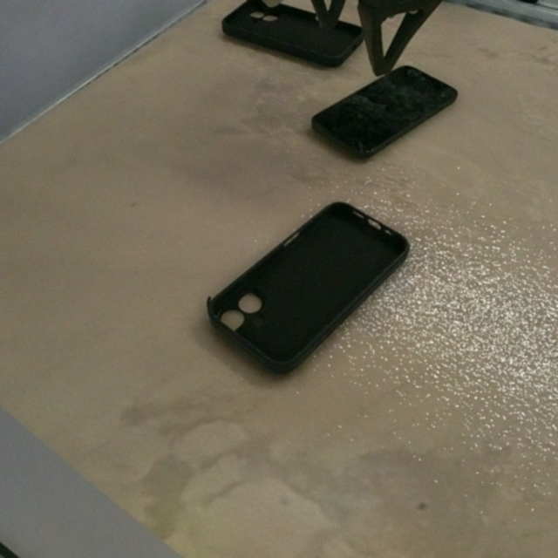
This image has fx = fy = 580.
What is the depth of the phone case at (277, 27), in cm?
68.6
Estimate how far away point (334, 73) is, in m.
0.61
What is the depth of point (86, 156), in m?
0.52
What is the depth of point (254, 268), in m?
0.42
